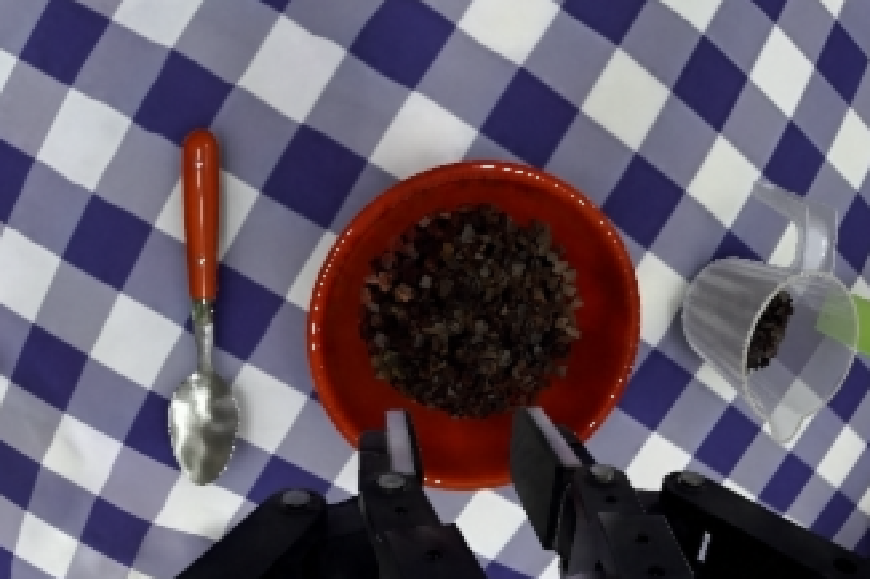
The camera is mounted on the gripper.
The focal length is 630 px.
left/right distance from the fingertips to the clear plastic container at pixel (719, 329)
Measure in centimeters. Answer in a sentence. Centering the tool tip on the clear plastic container at pixel (719, 329) calls for a sideways translation of 16.4 cm right.
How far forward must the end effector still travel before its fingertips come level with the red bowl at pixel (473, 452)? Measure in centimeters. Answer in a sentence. The along-axis distance from the fingertips to the red bowl at pixel (473, 452) works out to 14.8 cm.
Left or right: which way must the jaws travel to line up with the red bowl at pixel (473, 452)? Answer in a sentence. The red bowl at pixel (473, 452) is positioned to the gripper's right.
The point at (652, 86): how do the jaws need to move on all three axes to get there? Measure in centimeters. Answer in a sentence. The displacement from the fingertips to the point at (652, 86) in the end-effector frame is 14.1 cm right, 12.1 cm up and 18.4 cm forward.
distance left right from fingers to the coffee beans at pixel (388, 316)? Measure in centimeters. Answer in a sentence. The lateral move that lines the hand up with the coffee beans at pixel (388, 316) is 1.0 cm left.
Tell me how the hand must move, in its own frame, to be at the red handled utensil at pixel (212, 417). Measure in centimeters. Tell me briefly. Shift 10.9 cm left, 7.0 cm down and 17.6 cm forward.
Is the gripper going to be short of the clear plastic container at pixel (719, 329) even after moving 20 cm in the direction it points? no
